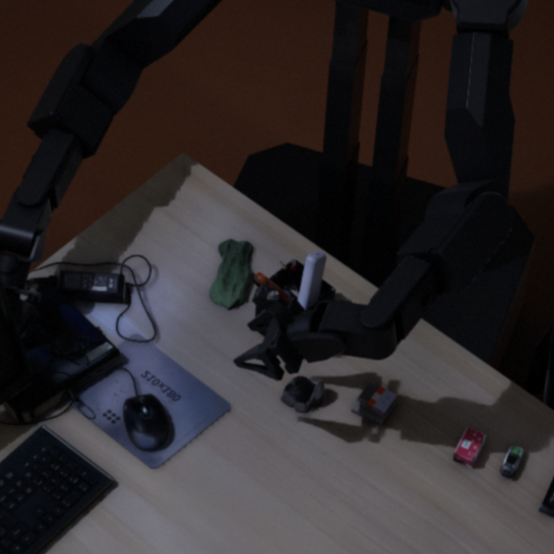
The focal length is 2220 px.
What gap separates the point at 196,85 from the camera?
4.987 meters

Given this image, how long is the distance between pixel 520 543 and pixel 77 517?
26.57 inches

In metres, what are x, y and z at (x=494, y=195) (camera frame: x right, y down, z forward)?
(0.331, -0.124, 3.380)

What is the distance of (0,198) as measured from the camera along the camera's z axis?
15.590 feet

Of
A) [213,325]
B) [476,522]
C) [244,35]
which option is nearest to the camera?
[476,522]

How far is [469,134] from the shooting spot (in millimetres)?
3423

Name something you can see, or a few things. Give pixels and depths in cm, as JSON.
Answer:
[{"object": "dark grey lumpy bowl", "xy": [299, 398], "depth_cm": 352.3}, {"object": "black mouse", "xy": [149, 410], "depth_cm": 346.0}, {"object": "black power adapter", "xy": [69, 286], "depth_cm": 361.7}, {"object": "black keyboard", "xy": [3, 539], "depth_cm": 332.1}, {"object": "green cloth", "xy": [235, 261], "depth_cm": 367.7}]

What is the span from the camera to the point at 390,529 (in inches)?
133.01

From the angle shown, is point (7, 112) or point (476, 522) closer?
point (476, 522)

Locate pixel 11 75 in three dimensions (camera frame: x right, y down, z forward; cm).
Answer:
(-59.6, -45.2, 498.5)

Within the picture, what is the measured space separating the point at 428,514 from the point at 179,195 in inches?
29.67

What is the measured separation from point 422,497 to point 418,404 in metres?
0.178

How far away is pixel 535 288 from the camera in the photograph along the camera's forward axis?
465.1 cm

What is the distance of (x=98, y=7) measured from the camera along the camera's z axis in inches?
202.15

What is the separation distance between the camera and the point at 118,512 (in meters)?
3.378

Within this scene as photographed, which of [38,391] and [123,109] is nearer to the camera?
[38,391]

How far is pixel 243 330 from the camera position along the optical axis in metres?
3.611

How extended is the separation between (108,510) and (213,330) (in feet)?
1.264
